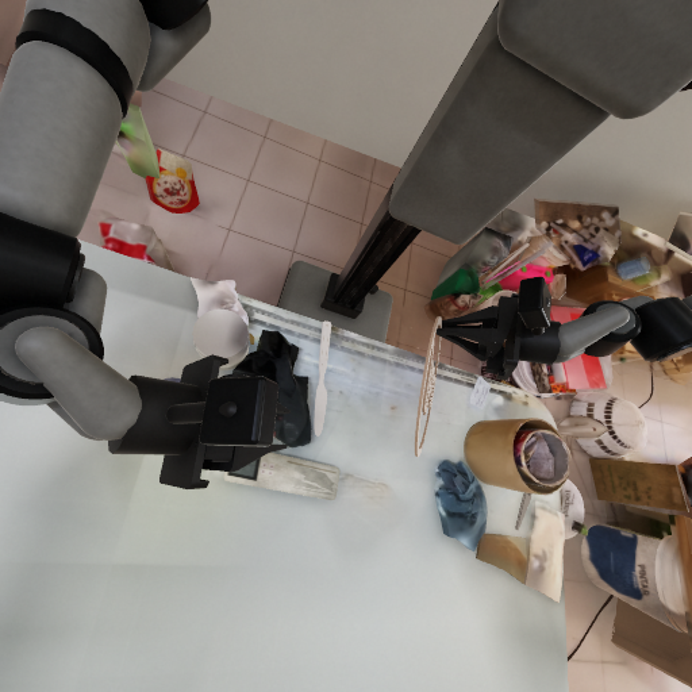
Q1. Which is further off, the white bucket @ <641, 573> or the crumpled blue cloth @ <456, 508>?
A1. white bucket

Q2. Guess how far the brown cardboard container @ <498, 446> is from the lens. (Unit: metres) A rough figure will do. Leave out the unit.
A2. 0.48

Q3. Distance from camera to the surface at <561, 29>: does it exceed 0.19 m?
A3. Yes

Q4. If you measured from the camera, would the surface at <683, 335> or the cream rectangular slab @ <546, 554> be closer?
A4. surface at <683, 335>

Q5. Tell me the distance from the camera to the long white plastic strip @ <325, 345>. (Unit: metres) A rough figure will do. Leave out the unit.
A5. 0.52

